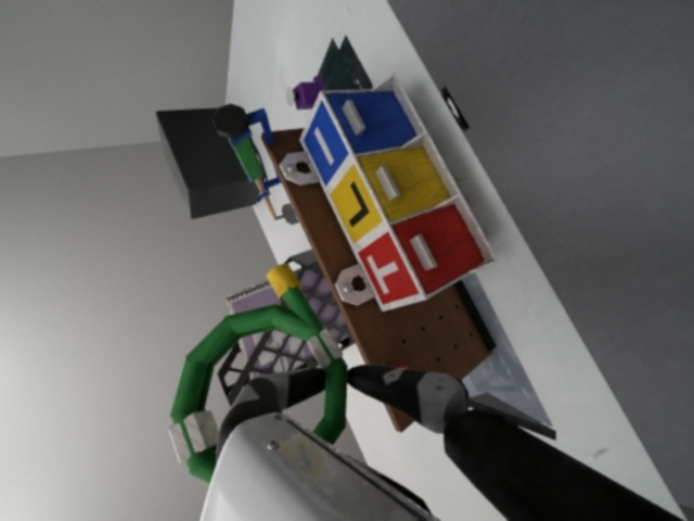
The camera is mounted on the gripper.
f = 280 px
Please compute the straight-line distance between the hose at pixel <192, 385> and the pegboard at pixel <452, 351>. Report lengths in metres.
Answer: ~0.309 m
Along the viewing direction, how far away is the yellow bin at pixel <396, 173>? Report lengths in metres.
Answer: ~0.297 m
Find the depth of the blue bin at pixel <357, 121>. Report lengths in metres.
Answer: ~0.280 m
Please report how much more distance separates the camera from the red bin at pixel <436, 240> than from the hose at pixel <192, 385>. Report lengths in metres.
Answer: ~0.159 m
